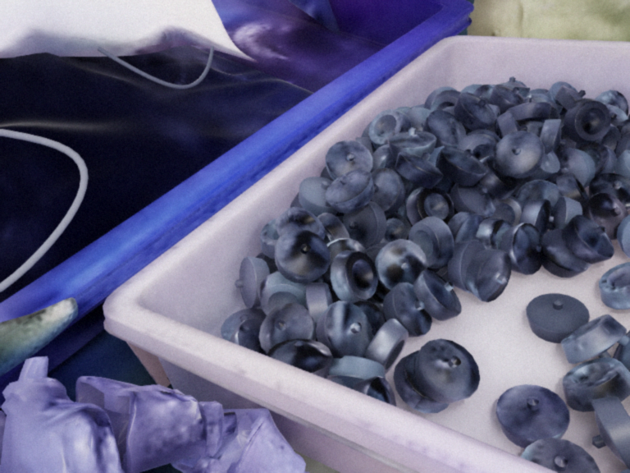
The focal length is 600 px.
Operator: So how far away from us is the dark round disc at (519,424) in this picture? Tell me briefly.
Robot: It's roughly 24.1 cm from the lens.
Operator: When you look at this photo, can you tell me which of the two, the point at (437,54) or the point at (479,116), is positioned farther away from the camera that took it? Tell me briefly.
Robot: The point at (437,54), by depth.
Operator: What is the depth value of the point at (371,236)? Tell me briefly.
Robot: That's 33.2 cm.
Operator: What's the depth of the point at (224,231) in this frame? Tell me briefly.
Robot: Depth: 32.5 cm.
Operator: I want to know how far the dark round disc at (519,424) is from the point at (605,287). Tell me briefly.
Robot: It comes to 9.9 cm.
